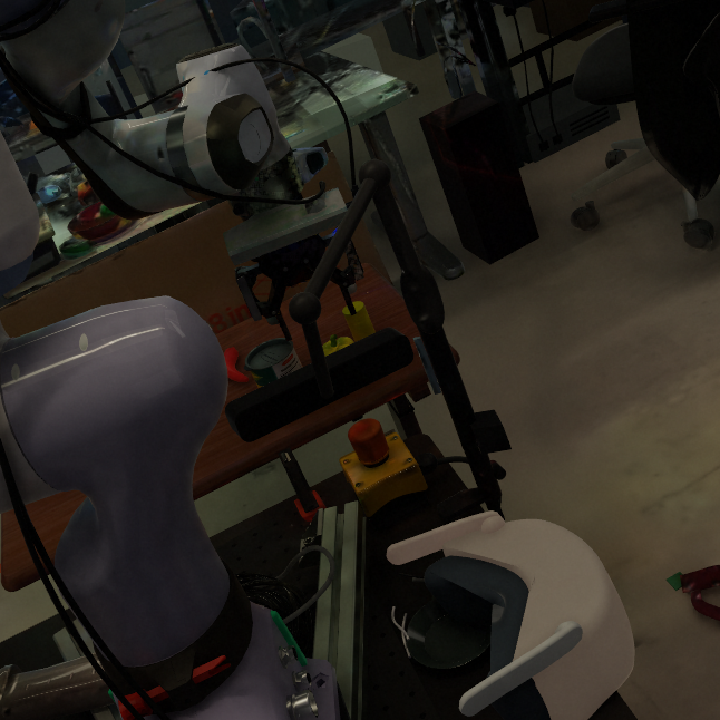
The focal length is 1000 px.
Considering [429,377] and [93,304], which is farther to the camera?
[93,304]

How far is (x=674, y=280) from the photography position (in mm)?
2582

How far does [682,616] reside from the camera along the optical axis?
1.74 metres

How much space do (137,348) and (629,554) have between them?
4.805ft

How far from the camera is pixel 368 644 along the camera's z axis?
94.3 cm

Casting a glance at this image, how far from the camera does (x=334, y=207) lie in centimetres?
104.5

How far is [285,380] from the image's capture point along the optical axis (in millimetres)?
887

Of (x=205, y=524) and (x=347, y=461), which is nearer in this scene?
(x=347, y=461)

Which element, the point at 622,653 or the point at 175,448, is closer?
the point at 175,448

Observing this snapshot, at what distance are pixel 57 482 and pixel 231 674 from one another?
20.8 centimetres

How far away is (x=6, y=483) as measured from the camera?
63.7 cm

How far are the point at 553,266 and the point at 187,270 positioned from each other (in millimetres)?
1587

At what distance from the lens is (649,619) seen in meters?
1.76

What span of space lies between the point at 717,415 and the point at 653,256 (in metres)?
0.71

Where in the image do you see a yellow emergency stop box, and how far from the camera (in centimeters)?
(387, 473), 106.1 centimeters

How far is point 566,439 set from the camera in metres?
2.22

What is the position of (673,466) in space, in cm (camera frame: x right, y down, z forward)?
(63.4, 21.4, 203.9)

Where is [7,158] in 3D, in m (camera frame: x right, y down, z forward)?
(-0.220, -0.126, 0.623)
